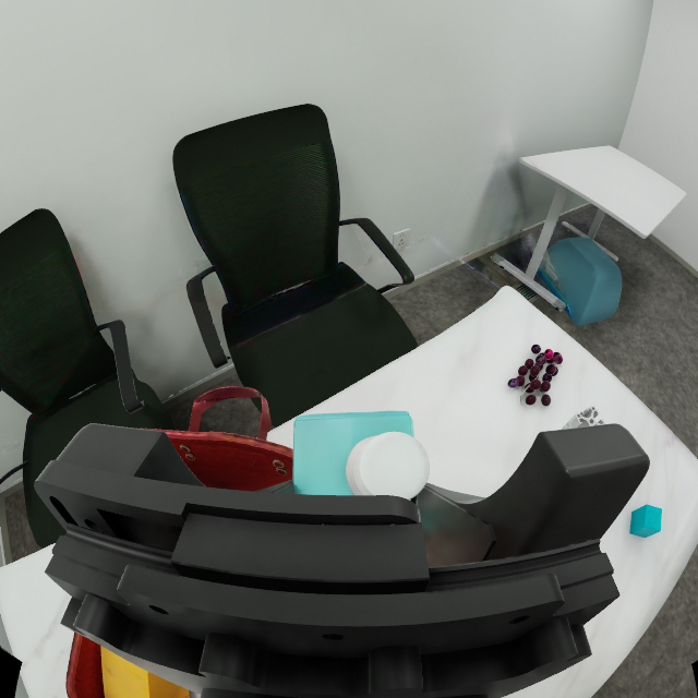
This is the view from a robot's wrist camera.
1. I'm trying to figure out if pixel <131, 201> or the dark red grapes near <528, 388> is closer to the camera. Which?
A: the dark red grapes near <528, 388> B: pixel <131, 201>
A: the dark red grapes near <528, 388>
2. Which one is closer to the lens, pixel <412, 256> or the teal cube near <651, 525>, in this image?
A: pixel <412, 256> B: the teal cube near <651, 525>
B: the teal cube near <651, 525>
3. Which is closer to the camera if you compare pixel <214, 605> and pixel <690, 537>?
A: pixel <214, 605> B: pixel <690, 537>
A: pixel <214, 605>
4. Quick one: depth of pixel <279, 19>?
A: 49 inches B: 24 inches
B: 24 inches
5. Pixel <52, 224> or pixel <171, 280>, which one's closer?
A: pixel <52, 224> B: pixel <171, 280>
A: pixel <52, 224>
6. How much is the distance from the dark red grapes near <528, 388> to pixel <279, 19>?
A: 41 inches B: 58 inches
A: 41 inches
